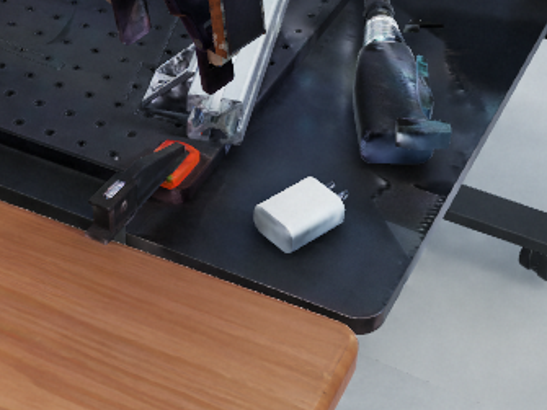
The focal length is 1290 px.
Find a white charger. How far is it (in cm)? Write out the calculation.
Location: (301, 218)
Opposite edges: (263, 235), (334, 193)
Apparent size = √((334 - 263)² + (235 - 193)²) = 82 px
Actual size ≈ 5.4 cm
Depth = focal length × actual size / apparent size = 1290 × 5.4 / 82 = 85.0 cm
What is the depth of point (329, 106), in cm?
97.7
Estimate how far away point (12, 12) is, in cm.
103.2
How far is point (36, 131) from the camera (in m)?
0.911
